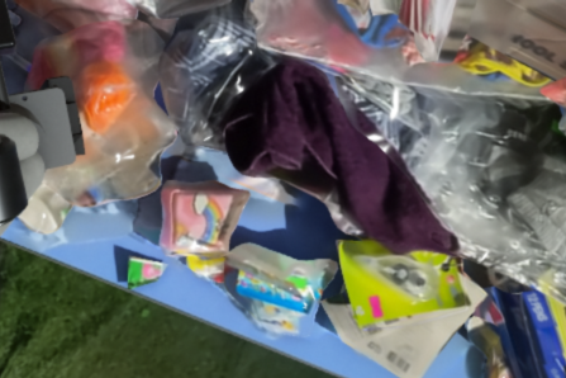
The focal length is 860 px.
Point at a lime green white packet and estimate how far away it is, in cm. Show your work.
Position in the image: (413, 294)
Edge pixels: (339, 259), (455, 333)
Apparent span = sqrt((455 - 339)^2 + (333 - 259)^2) = 138 px
True span ≈ 15.4 cm
Distance from the camera = focal length * true span / apparent span = 860 * 15.4 / 138 = 96.0 cm
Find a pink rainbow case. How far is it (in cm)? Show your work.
Position in the image: (214, 206)
Edge pixels: (162, 217), (239, 220)
Apparent span = sqrt((239 - 162)^2 + (220 - 217)^2) = 77 px
True span ≈ 8.0 cm
Distance from the camera = focal length * true span / apparent span = 860 * 8.0 / 77 = 89.4 cm
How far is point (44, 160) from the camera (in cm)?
65.9
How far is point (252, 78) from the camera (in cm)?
87.6
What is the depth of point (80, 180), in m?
0.87
